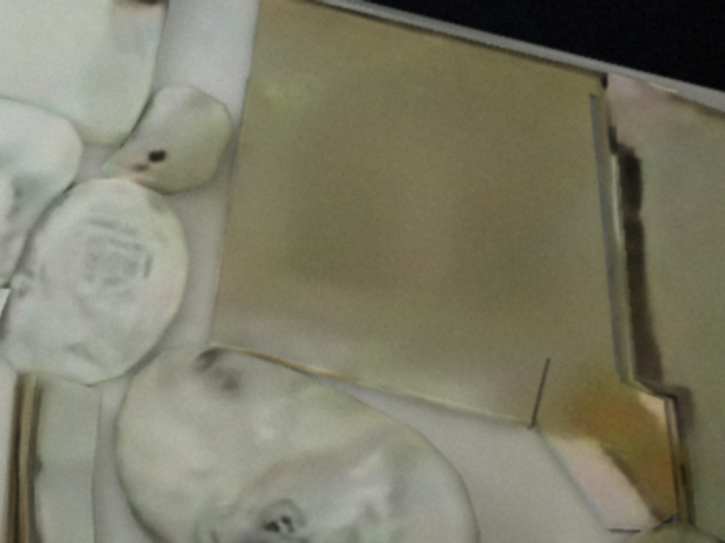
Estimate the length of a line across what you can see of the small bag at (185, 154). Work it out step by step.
Physical span ≈ 11.4 cm
Edges: (141, 121), (213, 175)
Apparent span = sqrt((213 - 141)^2 + (175 - 121)^2) = 90 px
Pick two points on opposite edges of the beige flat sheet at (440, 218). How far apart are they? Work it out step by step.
Physical span ≈ 51.6 cm
Edges: (233, 167), (605, 260)
Apparent span = sqrt((605 - 233)^2 + (260 - 167)^2) = 383 px
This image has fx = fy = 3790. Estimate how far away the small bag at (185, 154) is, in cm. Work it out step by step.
Distance from the camera = focal length * physical span / apparent span = 3790 * 11.4 / 90 = 480.1 cm
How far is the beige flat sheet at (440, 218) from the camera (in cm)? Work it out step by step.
Distance from the camera = focal length * physical span / apparent span = 3790 * 51.6 / 383 = 510.6 cm
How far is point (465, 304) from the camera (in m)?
4.853
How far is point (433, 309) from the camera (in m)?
4.837
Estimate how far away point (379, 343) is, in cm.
479.7
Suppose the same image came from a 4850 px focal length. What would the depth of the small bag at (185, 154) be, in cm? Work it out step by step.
Distance from the camera = focal length * physical span / apparent span = 4850 * 11.4 / 90 = 614.3 cm
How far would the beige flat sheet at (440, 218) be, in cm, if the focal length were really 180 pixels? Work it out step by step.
Distance from the camera = focal length * physical span / apparent span = 180 * 51.6 / 383 = 24.3 cm
